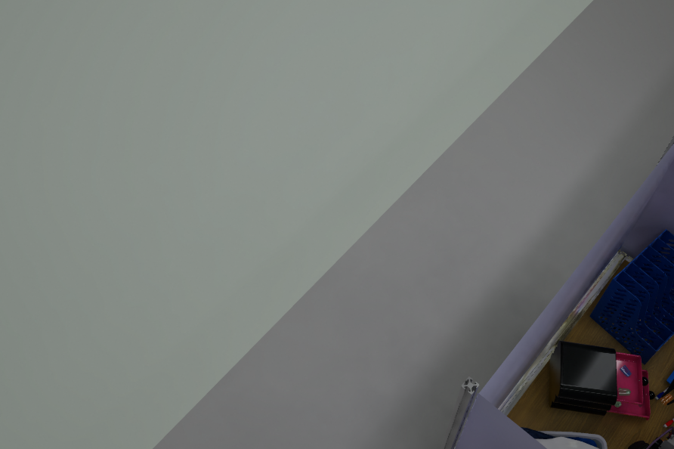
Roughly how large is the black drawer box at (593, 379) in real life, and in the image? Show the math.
Actual size ≈ 36.2 cm
Edge pixels: (549, 373), (648, 388)
Size in the image = sqrt((648 - 549)^2 + (388 - 373)^2) = 100 px
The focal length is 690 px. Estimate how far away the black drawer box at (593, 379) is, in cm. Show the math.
Distance from the camera = focal length * actual size / size in the image = 690 * 36.2 / 100 = 249.8 cm
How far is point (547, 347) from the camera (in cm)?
258.7
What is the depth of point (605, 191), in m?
3.903
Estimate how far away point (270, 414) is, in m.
3.168
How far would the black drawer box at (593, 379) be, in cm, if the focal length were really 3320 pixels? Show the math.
Distance from the camera = focal length * actual size / size in the image = 3320 * 36.2 / 100 = 1201.8 cm
